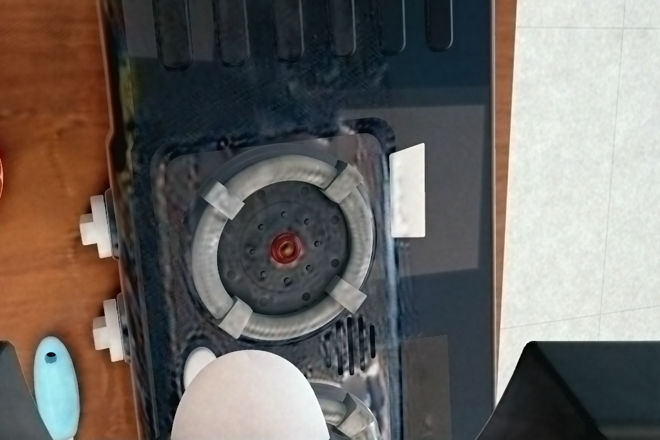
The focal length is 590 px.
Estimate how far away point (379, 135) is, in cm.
26.0
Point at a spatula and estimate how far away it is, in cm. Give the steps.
Pixel: (54, 379)
Edges: (35, 393), (78, 388)
Size in the image = sqrt((78 - 35)^2 + (393 - 388)^2) = 43 px
Real size: about 1.9 cm
Depth = focal length * real size / size in the image = 590 * 1.9 / 43 = 26.1 cm
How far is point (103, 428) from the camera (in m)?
0.290
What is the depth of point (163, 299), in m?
0.243
